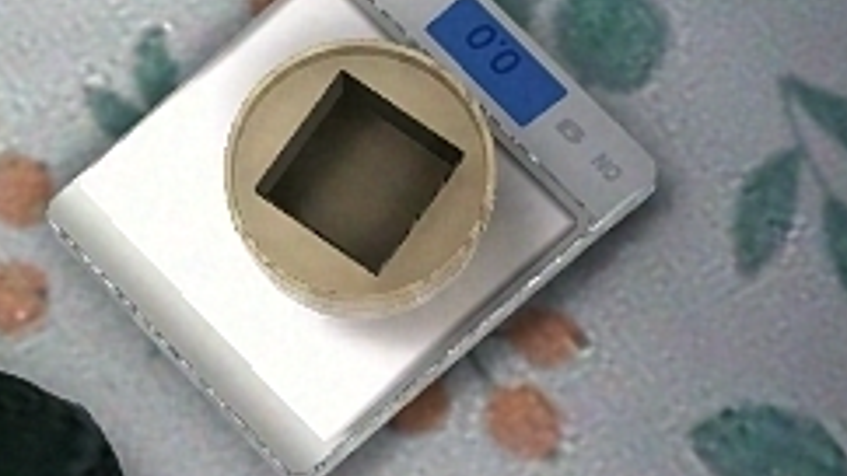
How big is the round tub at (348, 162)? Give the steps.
Physical size ≈ 7.1 cm
Edge pixels: (360, 39), (360, 318)
Size in pixels = 318 − 39 = 279 px
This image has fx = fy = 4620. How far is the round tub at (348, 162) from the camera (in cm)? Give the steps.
Distance from the camera = focal length × physical size / size in pixels = 4620 × 7.1 / 279 = 117.6 cm
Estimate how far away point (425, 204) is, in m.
1.175
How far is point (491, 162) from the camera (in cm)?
115.3
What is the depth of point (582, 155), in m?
1.186
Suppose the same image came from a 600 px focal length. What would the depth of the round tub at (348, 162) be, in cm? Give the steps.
Distance from the camera = focal length × physical size / size in pixels = 600 × 7.1 / 279 = 15.3 cm
